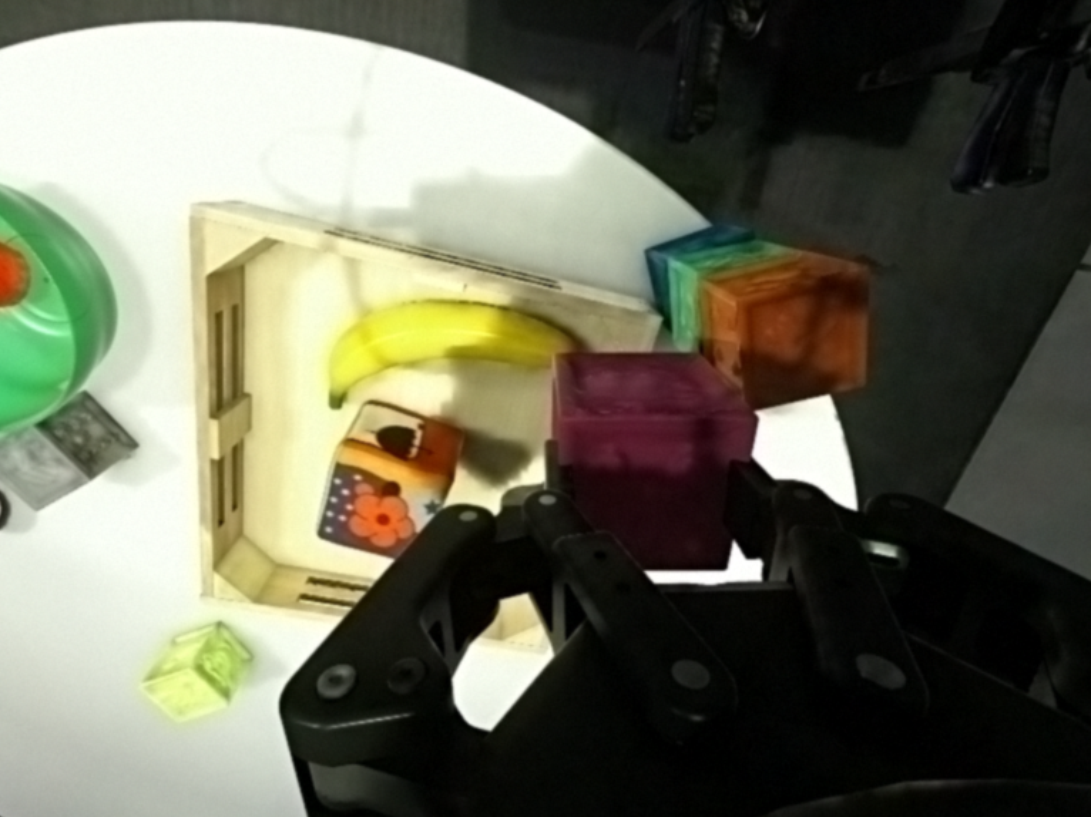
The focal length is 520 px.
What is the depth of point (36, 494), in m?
0.37
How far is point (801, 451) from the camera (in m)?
0.43
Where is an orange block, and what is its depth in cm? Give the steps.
Pixel: (799, 333)
Edges: (703, 347), (868, 310)
Size in pixels = sqrt((868 - 703)**2 + (347 - 310)**2) = 169 px
Physical size ~ 7.5 cm
Distance = focal length * physical size / size in pixels = 520 * 7.5 / 169 = 23.1 cm
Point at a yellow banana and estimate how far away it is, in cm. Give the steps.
Pixel: (392, 342)
Edges: (329, 364), (544, 323)
Size in pixels = sqrt((544 - 329)**2 + (364 - 323)**2) = 219 px
Physical size ~ 14.9 cm
Distance = focal length * physical size / size in pixels = 520 * 14.9 / 219 = 35.4 cm
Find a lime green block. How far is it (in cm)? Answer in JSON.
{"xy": [177, 678], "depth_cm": 44.6}
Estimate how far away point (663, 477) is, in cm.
14.9
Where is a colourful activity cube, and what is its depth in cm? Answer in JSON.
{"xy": [409, 476], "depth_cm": 33.0}
